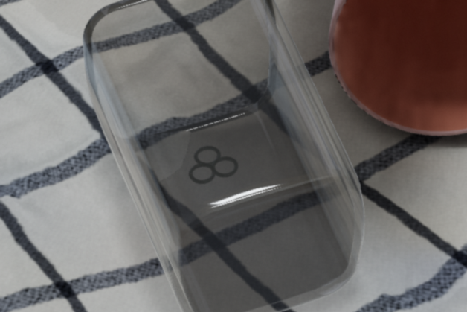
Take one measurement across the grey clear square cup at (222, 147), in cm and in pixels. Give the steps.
Physical size: about 6.4 cm
Endpoints: (128, 189), (323, 104)
Size in pixels = sqrt((323 - 128)^2 + (189 - 104)^2) = 213 px
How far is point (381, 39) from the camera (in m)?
0.436
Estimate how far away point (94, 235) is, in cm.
38.6
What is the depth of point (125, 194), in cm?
39.7
